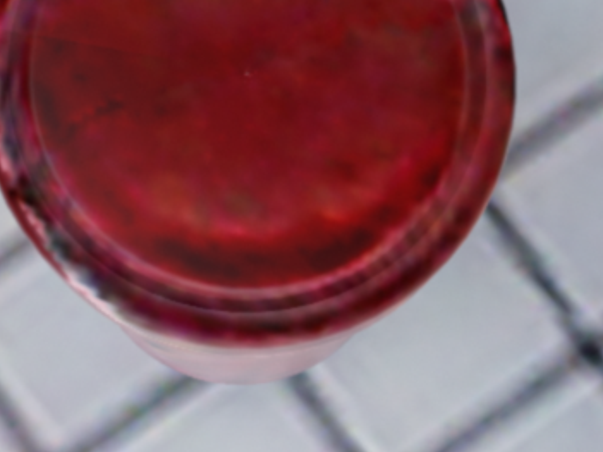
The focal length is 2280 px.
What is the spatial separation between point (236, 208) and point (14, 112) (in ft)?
0.090

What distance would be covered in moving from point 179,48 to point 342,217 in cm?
2.7

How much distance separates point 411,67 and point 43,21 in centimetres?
4.2

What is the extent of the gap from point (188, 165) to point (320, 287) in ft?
0.067

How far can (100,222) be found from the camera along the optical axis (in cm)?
25.7

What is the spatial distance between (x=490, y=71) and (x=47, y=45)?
0.051 metres

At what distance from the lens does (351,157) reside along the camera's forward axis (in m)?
0.259

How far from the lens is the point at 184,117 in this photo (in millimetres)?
259

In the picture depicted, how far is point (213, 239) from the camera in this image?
0.258m

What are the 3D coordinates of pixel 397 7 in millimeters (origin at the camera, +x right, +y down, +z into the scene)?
(11, -25, 261)

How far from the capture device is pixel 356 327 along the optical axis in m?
0.262

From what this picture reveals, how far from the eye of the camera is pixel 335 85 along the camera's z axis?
0.260 m

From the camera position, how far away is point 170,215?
258mm

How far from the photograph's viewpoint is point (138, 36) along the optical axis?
0.260m

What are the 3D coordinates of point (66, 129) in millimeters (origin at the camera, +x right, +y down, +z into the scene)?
(-27, -11, 258)

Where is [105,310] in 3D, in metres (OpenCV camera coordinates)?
(-0.022, 0.010, 0.260)

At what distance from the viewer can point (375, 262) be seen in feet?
0.849
